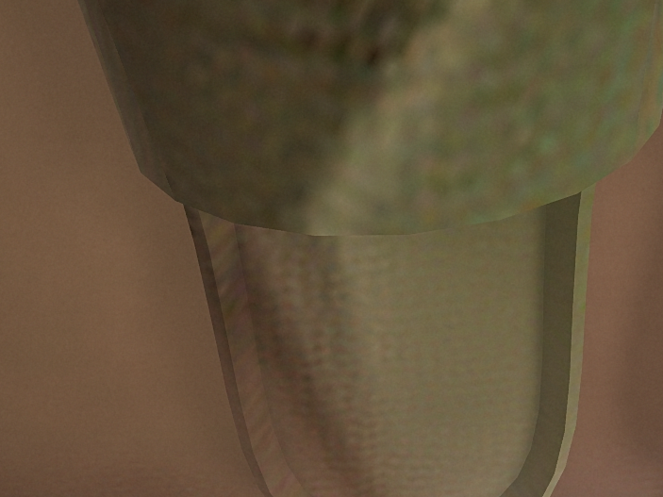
**Please determine how far apart pixel (549, 122) and pixel (281, 374) are. Report lengths in centimeters.**
9.5

**I want to know how far pixel (549, 122) is from the camera. Report lengths in centimeters.**
8.9

**Tell me which of pixel (487, 30) and pixel (537, 417) is more distant from the lens.**
pixel (537, 417)

**At what distance from the camera does pixel (528, 224) appear? Report lengths in centimeters.**
14.4

